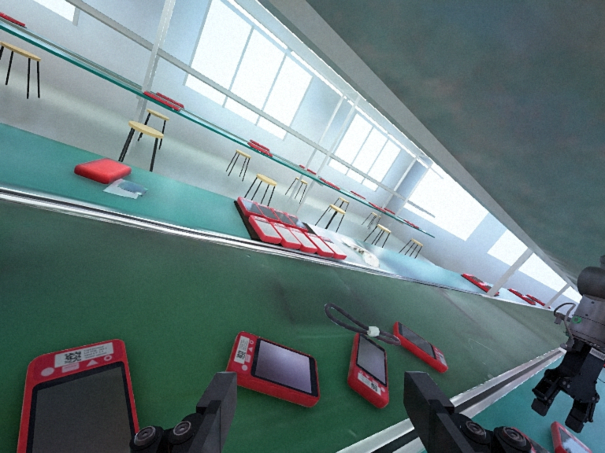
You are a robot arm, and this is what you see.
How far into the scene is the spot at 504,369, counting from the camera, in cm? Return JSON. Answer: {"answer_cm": 67.9}
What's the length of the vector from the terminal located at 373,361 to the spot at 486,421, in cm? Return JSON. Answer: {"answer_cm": 27.5}
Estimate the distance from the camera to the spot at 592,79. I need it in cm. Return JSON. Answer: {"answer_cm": 23.6}
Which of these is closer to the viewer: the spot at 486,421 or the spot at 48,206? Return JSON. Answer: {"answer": "spot at 48,206"}
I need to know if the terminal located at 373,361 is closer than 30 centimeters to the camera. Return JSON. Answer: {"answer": false}
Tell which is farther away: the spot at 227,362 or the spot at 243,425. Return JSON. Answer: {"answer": "spot at 227,362"}
